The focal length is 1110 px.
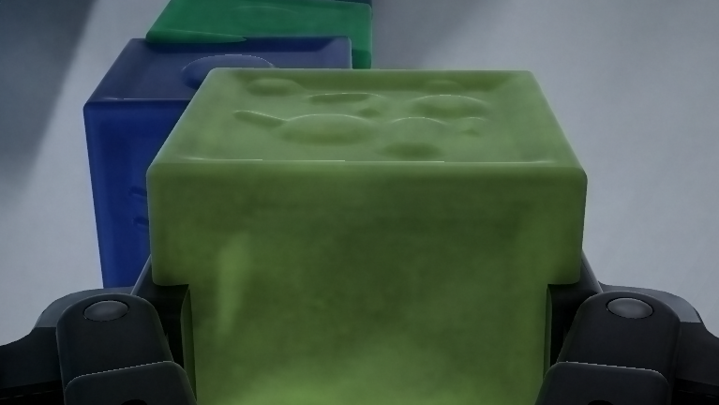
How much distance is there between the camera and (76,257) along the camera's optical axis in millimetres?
407

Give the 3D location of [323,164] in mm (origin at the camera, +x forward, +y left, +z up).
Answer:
(136, 4, 5)

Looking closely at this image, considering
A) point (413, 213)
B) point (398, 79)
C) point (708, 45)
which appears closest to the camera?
point (413, 213)

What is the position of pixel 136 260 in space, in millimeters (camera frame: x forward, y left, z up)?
(236, 47, -12)

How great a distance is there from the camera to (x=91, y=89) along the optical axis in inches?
15.05

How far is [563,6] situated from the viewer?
37.1cm

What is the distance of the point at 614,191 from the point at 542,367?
0.263 m

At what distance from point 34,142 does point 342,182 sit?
0.914 ft

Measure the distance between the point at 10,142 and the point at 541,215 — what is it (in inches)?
11.50

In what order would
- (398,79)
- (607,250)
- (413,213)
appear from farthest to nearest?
(607,250), (398,79), (413,213)

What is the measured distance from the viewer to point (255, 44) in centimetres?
26.6

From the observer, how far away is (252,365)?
0.478 ft

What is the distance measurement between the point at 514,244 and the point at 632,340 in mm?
24

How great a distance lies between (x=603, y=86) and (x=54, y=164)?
193 millimetres

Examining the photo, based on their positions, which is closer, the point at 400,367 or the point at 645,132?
the point at 400,367

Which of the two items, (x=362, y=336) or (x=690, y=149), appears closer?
(x=362, y=336)

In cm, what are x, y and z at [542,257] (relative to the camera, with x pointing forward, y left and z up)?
(13.9, -2.3, -0.7)

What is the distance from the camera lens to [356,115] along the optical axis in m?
0.163

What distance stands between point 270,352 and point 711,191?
288 mm

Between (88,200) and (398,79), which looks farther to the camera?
(88,200)

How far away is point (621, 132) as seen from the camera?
388mm

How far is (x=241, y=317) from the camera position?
143 millimetres

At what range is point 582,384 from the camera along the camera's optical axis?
10.3 centimetres
